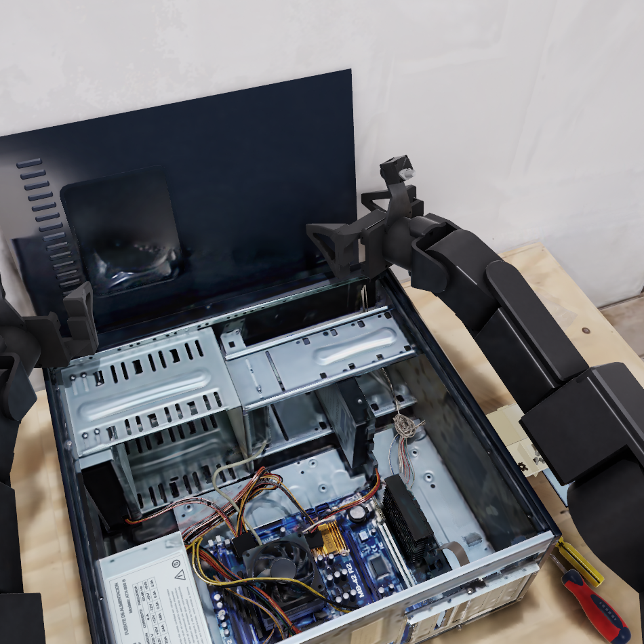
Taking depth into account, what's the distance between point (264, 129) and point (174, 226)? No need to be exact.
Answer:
15 cm
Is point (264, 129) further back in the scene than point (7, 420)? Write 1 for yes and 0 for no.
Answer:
1
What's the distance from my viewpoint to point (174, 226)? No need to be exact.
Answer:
84 cm
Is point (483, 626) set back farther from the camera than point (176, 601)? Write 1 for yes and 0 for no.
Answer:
1
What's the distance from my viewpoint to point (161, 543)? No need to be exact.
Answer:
68 cm
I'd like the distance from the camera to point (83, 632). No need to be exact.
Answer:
78 cm
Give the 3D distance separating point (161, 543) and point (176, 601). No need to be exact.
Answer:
6 cm
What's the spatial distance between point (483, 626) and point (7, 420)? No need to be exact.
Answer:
54 cm
